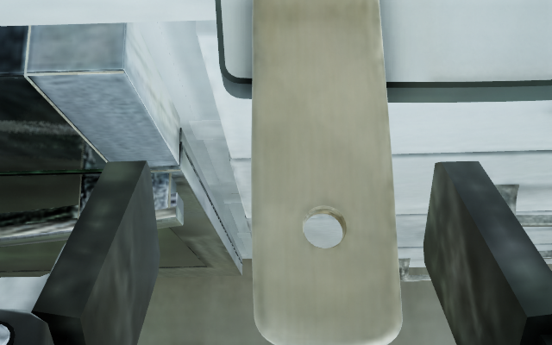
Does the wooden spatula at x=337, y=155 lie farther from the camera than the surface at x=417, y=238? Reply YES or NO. NO
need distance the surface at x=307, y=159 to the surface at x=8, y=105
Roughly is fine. Approximately 19 centimeters.
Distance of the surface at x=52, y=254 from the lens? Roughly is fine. 66 centimeters from the camera.
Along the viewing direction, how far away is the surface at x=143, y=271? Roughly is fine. Close to 10 centimeters.
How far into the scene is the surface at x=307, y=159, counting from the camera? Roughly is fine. Looks like 12 centimeters.
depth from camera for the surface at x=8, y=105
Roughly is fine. The camera is 26 centimeters from the surface at x=8, y=105.
